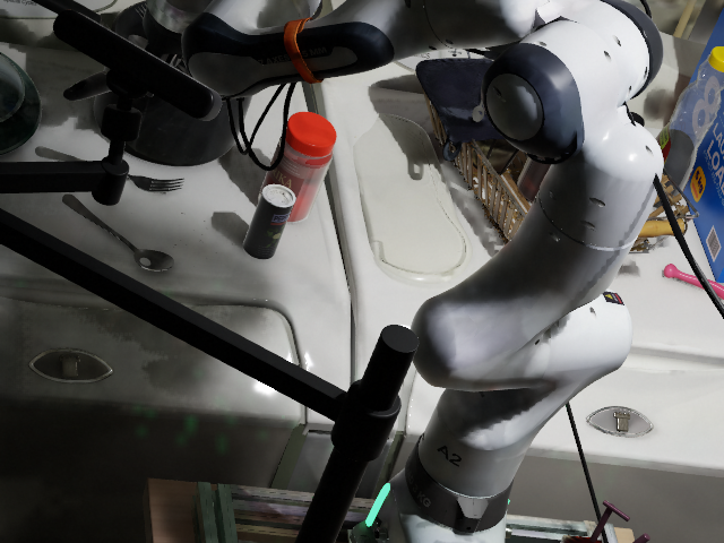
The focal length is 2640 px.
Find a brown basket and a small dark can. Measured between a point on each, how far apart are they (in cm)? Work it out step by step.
Brown basket: at (499, 183), depth: about 326.1 cm
Small dark can: at (265, 240), depth: about 315.7 cm
Difference in the image plane: about 29.4 cm
Depth difference = 326.1 - 315.7 = 10.4 cm
Total distance = sqrt(difference in the image plane^2 + depth difference^2) = sqrt(29.4^2 + 10.4^2) = 31.2 cm
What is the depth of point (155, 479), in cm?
303.8
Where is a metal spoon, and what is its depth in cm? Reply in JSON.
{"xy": [70, 201], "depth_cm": 315.7}
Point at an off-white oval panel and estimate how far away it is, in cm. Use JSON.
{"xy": [399, 169], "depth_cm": 337.5}
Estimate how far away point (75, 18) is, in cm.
243.7
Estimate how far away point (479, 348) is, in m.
2.709
